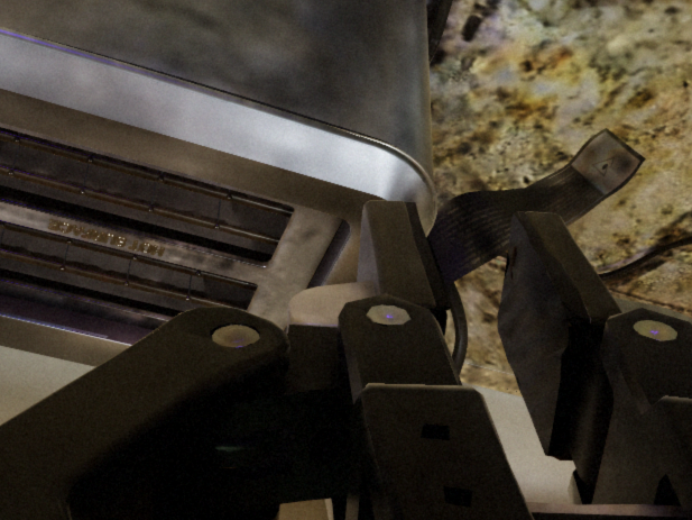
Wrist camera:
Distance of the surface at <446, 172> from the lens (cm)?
69.1

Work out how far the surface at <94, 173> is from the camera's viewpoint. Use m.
0.487

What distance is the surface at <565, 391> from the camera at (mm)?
137

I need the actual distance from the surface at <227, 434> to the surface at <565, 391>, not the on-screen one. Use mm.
47

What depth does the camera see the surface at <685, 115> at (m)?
0.653

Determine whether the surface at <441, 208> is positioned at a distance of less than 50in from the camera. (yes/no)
Yes

